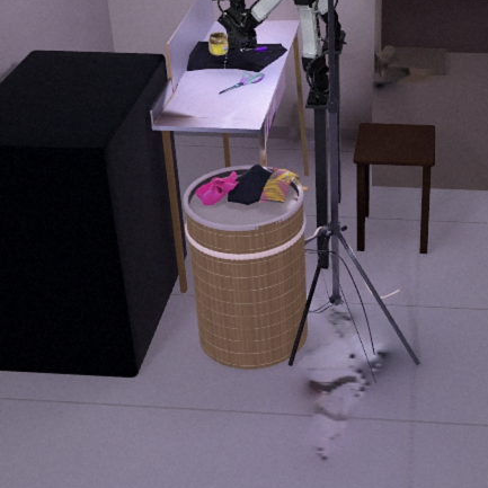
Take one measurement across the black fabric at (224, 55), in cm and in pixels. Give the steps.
True span ≈ 35.5 cm
Edges: (189, 55), (280, 57)
Apparent span = √((280 - 189)² + (57 - 55)²) = 91 px
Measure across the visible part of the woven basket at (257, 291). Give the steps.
True span ≈ 38.3 cm
Edges: (191, 271), (305, 263)
Apparent span = √((305 - 191)² + (271 - 263)²) = 114 px
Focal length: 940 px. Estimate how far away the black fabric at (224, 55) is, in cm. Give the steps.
Depth = focal length × true span / apparent span = 940 × 35.5 / 91 = 366.7 cm
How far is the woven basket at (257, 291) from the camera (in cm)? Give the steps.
Depth = focal length × true span / apparent span = 940 × 38.3 / 114 = 315.8 cm
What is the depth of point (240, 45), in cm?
348.1
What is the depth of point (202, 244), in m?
3.037
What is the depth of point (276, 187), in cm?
309.7
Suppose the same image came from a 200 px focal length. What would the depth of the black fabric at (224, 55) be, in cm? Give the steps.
Depth = focal length × true span / apparent span = 200 × 35.5 / 91 = 78.0 cm
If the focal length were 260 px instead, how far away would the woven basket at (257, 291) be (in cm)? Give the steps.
Depth = focal length × true span / apparent span = 260 × 38.3 / 114 = 87.4 cm
